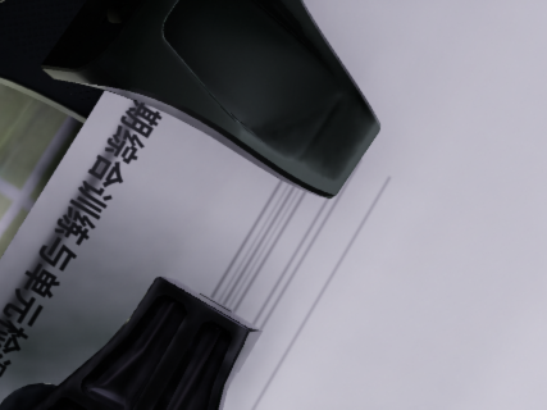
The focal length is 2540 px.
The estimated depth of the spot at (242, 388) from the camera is 583 millimeters.
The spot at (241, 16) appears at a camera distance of 530 millimeters.
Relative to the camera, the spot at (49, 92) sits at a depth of 587 millimeters.
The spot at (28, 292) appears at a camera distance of 579 millimeters.
